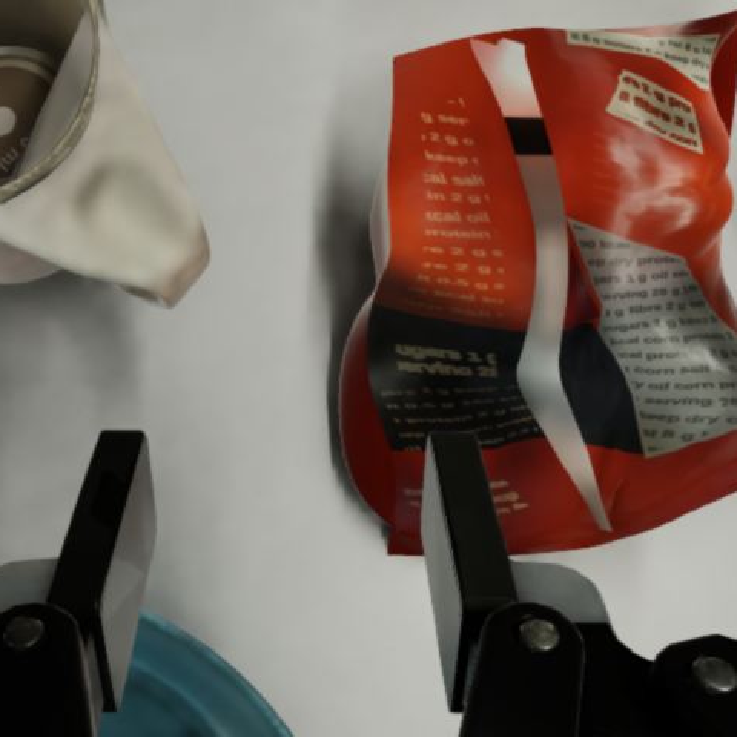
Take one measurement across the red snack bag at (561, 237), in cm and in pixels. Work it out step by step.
True span ≈ 14.3 cm
Edge pixels: (530, 27), (607, 543)
Span in pixels = √((607 − 530)² + (543 − 27)²) = 522 px
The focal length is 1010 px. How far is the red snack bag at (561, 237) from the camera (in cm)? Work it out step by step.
Distance = focal length × true span ÷ span in pixels = 1010 × 14.3 ÷ 522 = 27.7 cm
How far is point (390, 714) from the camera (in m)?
0.31
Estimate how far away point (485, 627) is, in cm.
11.8
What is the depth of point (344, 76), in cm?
34.1
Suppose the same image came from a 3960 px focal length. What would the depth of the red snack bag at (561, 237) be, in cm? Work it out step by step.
Distance = focal length × true span ÷ span in pixels = 3960 × 14.3 ÷ 522 = 108.5 cm
